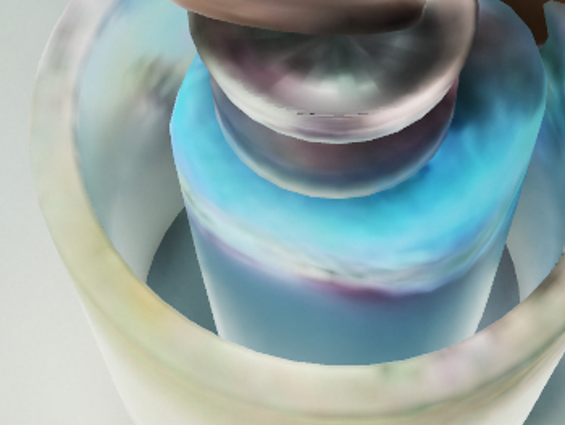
the blue bottle at column 394, row 99 depth value:
156 millimetres
the spot at pixel column 541, row 96 vs the spot at pixel column 280, row 351 farther:
the spot at pixel column 280, row 351
closest between the spot at pixel column 209, row 395 and the spot at pixel column 183, row 71:
the spot at pixel column 209, row 395
the spot at pixel column 97, row 164 range from camera:
210 millimetres
